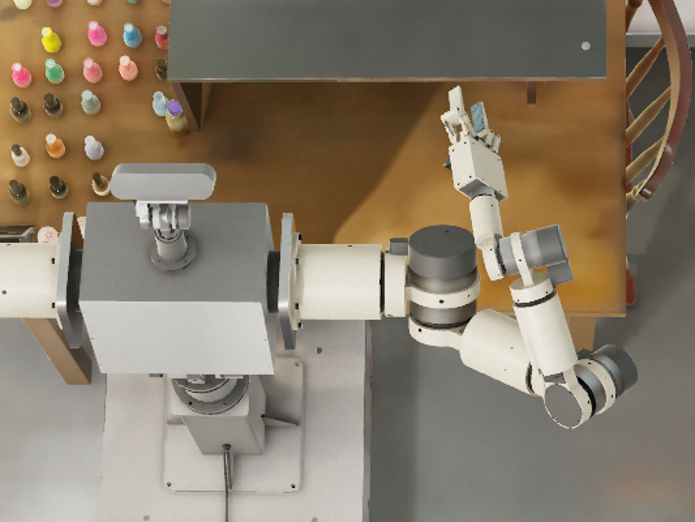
Along the optical axis, the surface at (30, 402) is offset behind the surface at (251, 5) by 0.95 meters.
Along the camera's viewing axis, the surface at (438, 276) is 4.34 meters out.
Taking depth into account, the surface at (438, 276) and the surface at (303, 362) are 1.00 meters apart.
distance from the surface at (612, 443) to the surface at (590, 30) is roughly 1.18 meters
As for the surface at (612, 443) and the surface at (590, 30), the farther away is the surface at (612, 443).
